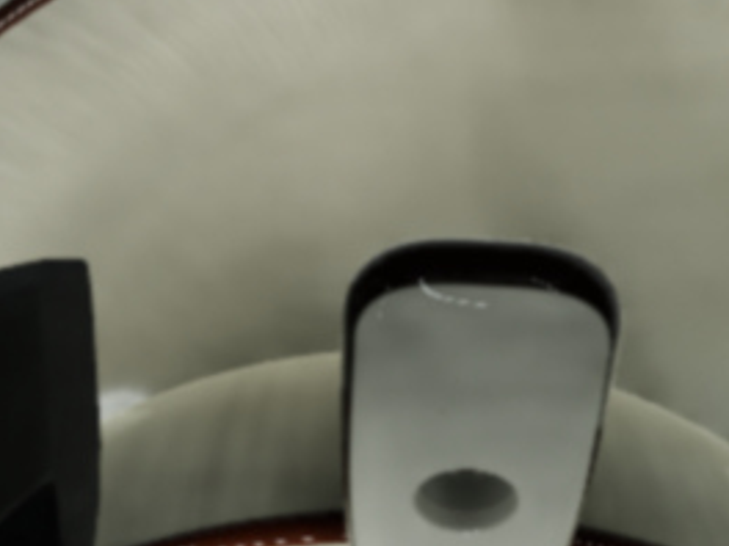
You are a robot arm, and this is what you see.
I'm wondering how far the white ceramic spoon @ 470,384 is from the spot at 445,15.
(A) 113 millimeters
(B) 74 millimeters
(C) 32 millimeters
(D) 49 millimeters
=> (B) 74 millimeters
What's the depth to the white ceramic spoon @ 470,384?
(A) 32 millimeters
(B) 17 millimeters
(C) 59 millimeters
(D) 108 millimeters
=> (D) 108 millimeters
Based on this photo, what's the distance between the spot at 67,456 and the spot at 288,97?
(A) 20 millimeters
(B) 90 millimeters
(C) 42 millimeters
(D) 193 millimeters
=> (B) 90 millimeters
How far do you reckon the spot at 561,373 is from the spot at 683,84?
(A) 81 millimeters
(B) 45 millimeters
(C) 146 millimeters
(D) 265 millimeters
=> (A) 81 millimeters
